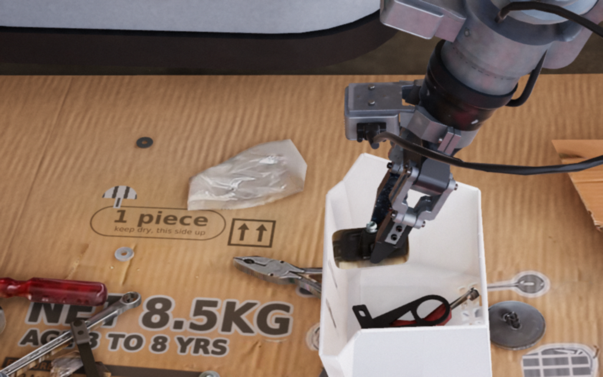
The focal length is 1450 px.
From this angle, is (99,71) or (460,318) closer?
(460,318)

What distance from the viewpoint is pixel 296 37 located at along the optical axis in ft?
5.007

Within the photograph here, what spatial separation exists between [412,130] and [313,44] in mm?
451

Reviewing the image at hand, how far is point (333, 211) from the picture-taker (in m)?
1.312

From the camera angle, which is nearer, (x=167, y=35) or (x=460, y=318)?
(x=460, y=318)

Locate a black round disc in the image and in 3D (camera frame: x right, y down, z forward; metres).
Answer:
(525, 328), at (0.205, 0.128, 1.322)

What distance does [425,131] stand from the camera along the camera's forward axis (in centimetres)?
109.7

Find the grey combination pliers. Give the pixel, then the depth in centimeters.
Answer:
[253,268], 138.5 centimeters

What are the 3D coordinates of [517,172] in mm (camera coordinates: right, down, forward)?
(137, -10, 914)

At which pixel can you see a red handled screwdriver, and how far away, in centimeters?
[11, 287], 136.4 centimeters

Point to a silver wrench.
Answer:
(65, 339)

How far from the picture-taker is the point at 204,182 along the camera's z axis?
1.483 meters

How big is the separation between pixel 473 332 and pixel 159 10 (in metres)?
0.540

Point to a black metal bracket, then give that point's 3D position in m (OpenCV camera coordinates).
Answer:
(394, 314), at (0.084, 0.113, 1.295)

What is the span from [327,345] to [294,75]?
528 millimetres

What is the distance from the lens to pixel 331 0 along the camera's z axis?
151.0 cm

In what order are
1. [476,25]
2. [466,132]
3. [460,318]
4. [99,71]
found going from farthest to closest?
[99,71], [460,318], [466,132], [476,25]

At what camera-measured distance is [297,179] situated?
148.6 cm

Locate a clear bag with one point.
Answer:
[277,161]

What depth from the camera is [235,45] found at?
60.27 inches

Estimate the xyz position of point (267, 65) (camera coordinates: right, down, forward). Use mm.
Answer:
(-36, -132, 1546)

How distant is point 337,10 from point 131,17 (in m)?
0.216

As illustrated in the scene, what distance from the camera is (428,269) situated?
1.343 meters
